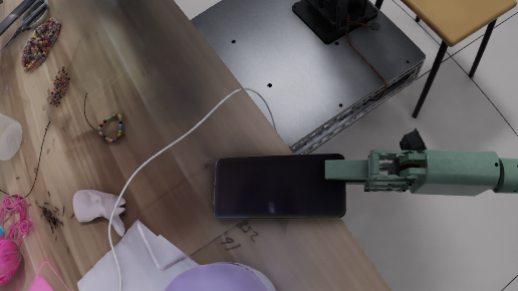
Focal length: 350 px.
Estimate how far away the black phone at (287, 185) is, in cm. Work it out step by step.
Physical size ≈ 16.4 cm
Opposite edges: (214, 187), (346, 185)
Size in the image = √((346 − 214)² + (187 − 185)²) = 132 px
Distance = focal length × physical size ÷ size in the image = 350 × 16.4 ÷ 132 = 43.5 cm
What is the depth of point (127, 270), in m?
0.45
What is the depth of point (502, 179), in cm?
38.9
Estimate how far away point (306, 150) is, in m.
0.95
